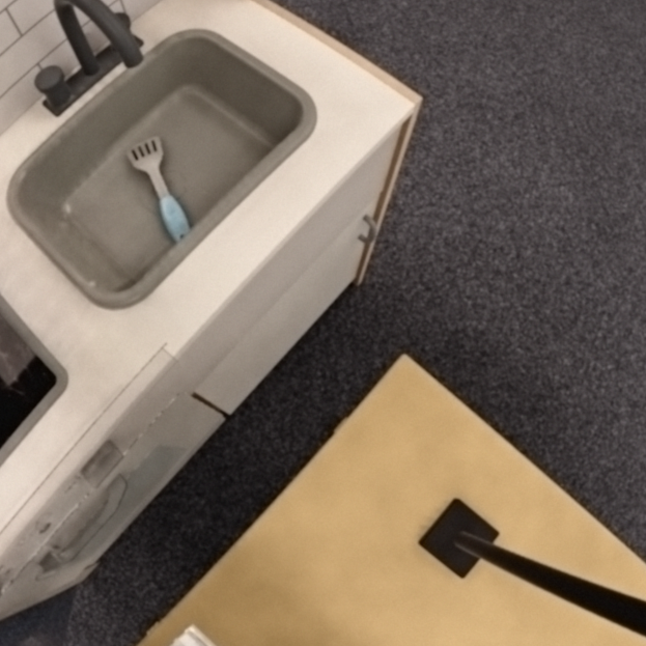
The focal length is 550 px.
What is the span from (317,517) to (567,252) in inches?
33.15

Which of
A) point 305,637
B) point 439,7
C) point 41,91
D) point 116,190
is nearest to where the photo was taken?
point 305,637

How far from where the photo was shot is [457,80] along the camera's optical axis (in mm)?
1097

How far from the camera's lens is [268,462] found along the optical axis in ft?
2.920

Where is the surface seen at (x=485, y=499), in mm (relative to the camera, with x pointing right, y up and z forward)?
(121, -131, 385)

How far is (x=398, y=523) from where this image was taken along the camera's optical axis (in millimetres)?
378

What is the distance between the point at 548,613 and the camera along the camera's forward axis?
0.363 meters

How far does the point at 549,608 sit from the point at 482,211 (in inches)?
31.40

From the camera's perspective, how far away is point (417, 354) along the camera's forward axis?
37.23 inches

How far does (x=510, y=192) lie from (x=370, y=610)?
2.902 ft

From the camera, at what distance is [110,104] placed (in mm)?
452

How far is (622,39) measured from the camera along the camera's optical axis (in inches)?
46.14

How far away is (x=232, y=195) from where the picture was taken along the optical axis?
421 millimetres

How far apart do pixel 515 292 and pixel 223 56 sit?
2.330 ft

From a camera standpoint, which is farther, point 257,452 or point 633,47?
point 633,47

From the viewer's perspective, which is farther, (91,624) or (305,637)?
(91,624)

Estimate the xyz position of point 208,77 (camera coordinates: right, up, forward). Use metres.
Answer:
(-0.111, 0.242, 0.498)

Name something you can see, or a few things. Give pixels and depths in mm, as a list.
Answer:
- oven door [140,475]: 620 mm
- sink door [254,363]: 734 mm
- spatula [177,217]: 471 mm
